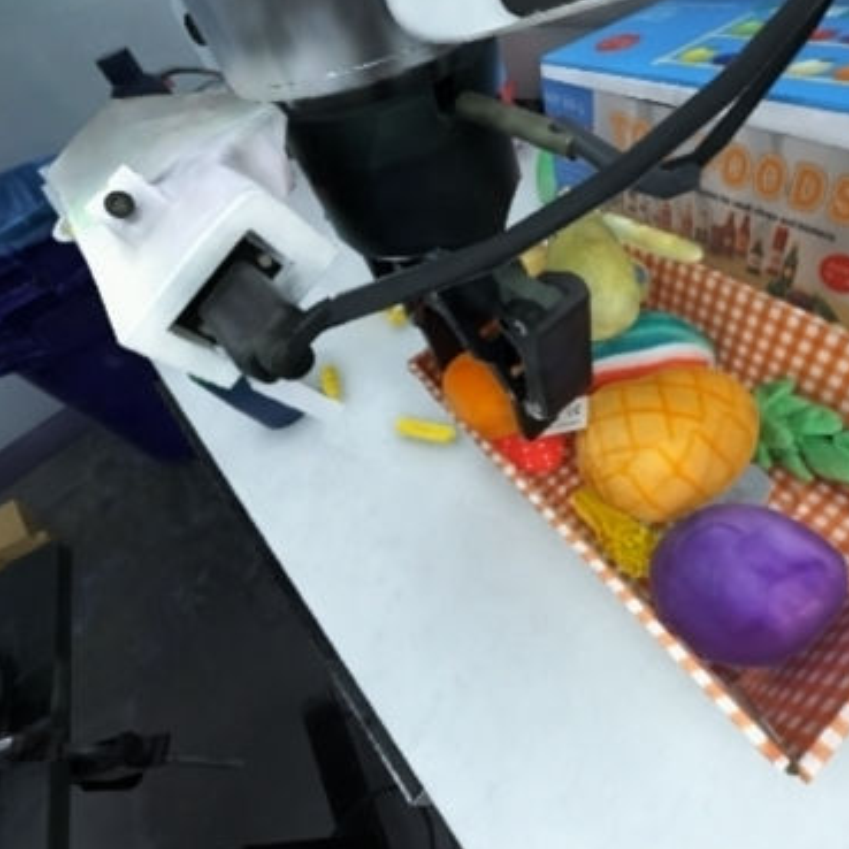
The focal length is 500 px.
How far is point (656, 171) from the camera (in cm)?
10.3
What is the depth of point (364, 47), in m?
0.118
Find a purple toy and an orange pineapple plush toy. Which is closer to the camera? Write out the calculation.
Purple toy: pixel (758, 599), depth ≈ 20.9 cm
Orange pineapple plush toy: pixel (698, 445), depth ≈ 24.2 cm
Depths: 20.9 < 24.2
Closer: purple toy
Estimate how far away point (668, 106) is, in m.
0.311
